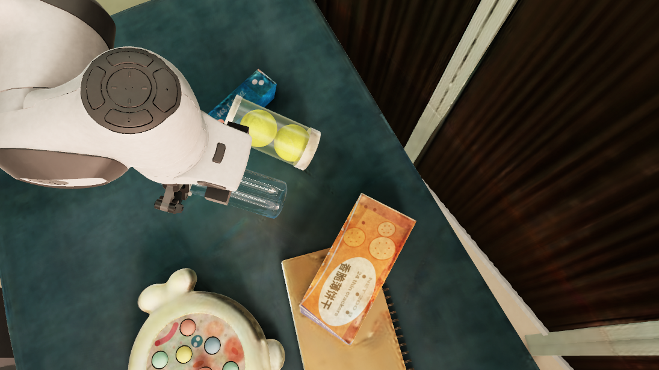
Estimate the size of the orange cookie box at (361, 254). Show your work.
Actual size: about 20.4 cm
Endpoints: (323, 327), (388, 206)
Size in the image = sqrt((388 - 323)^2 + (327 - 206)^2) = 137 px
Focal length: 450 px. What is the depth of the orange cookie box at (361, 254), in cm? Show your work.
Depth = focal length * actual size / size in the image = 450 * 20.4 / 137 = 67.0 cm
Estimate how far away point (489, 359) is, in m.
0.660
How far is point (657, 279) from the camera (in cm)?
79.7
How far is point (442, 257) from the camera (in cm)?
72.4
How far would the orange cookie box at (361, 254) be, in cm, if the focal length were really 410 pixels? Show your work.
Depth = focal length * actual size / size in the image = 410 * 20.4 / 137 = 61.1 cm
